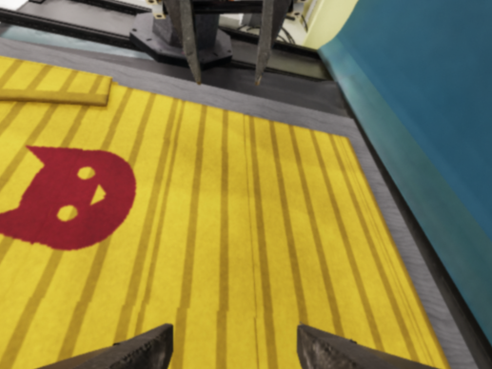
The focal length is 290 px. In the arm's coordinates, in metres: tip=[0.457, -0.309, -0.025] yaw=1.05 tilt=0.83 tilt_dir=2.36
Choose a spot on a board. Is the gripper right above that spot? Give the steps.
Board: pixel (304, 115)
Where the gripper would land: (202, 365)
Offset right in the picture ≈ 0.123 m
Offset up in the picture ≈ 0.284 m
Picture right, in the arm's axes = (cos(yaw), sin(yaw)) = (cos(1.05), sin(1.05)) = (0.498, 0.867)
Picture up, in the arm's axes = (-sin(yaw), cos(yaw)) = (-0.867, 0.498)
Move = offset right × picture right + offset up × picture up = 0.123 × (0.498, 0.867) + 0.284 × (-0.867, 0.498) = (-0.185, 0.248) m
New position = tip + move = (0.457, -0.309) + (-0.185, 0.248) = (0.272, -0.061) m
Distance to move = √((-0.185)² + 0.248²) = 0.309 m
Lined up (within 0.02 m)? 0.309 ≥ 0.02, so no
